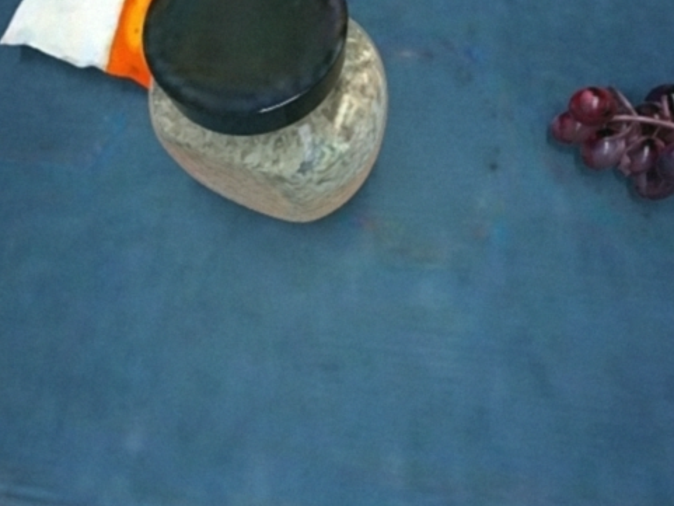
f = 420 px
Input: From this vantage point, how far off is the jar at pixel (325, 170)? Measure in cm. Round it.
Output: It's 15 centimeters away.
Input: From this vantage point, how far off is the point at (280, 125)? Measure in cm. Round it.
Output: It's 13 centimeters away.
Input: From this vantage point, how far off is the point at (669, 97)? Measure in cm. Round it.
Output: It's 21 centimeters away.
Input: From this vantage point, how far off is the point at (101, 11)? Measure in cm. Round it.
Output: It's 22 centimeters away.
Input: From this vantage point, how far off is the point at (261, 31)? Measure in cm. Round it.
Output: It's 12 centimeters away.
